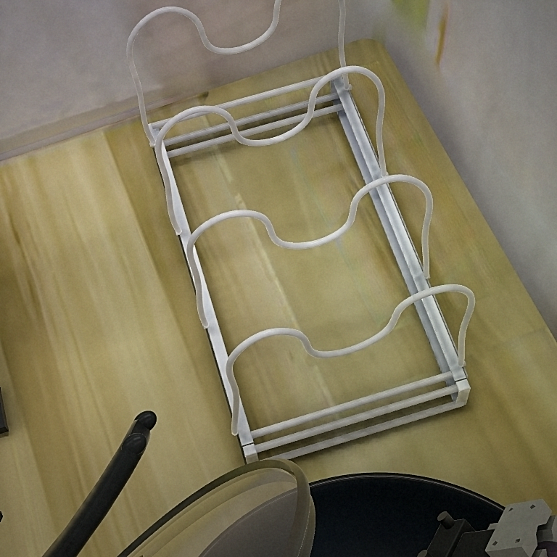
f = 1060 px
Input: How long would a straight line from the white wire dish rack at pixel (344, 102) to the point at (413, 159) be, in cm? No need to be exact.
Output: 8 cm
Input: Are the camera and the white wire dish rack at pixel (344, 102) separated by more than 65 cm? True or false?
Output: True
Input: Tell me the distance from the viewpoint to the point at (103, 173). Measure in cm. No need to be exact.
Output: 95 cm
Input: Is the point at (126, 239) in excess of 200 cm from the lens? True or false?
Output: False
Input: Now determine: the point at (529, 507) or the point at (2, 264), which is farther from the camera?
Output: The point at (2, 264)
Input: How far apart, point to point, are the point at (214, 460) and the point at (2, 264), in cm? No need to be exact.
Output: 26 cm
